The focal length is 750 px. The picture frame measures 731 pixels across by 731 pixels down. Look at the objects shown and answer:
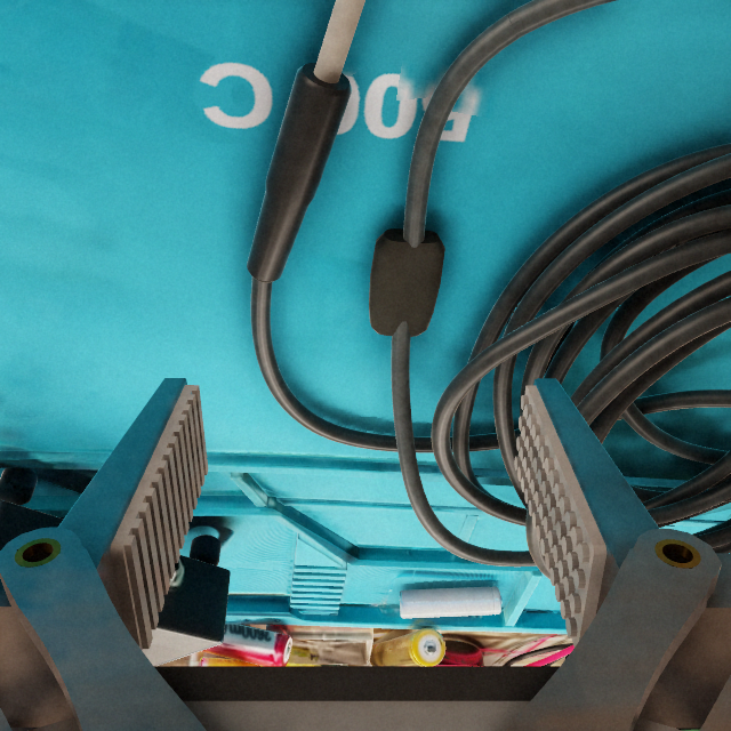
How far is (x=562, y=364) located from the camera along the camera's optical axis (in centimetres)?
23.9

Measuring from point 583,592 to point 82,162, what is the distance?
0.166 metres

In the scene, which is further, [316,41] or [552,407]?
[316,41]

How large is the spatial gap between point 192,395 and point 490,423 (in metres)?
0.156

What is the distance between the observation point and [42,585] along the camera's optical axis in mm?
98

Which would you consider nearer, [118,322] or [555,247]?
[555,247]

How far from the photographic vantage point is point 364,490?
317 millimetres

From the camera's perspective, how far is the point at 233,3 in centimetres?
17.7

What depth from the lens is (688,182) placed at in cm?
19.7

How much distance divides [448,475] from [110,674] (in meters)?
0.183

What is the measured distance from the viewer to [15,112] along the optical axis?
7.55 inches

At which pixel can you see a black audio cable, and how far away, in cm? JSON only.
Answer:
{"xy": [632, 281], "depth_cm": 20.2}

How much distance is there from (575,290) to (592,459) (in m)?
0.092

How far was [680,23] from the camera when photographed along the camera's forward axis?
182 millimetres

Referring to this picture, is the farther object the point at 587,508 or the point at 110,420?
the point at 110,420

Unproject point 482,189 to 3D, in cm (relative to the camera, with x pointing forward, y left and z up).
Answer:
(21.4, -3.3, 5.0)

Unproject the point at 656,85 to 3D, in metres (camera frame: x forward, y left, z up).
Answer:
(0.193, -0.075, 0.072)

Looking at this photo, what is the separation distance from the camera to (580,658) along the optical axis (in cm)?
8.7
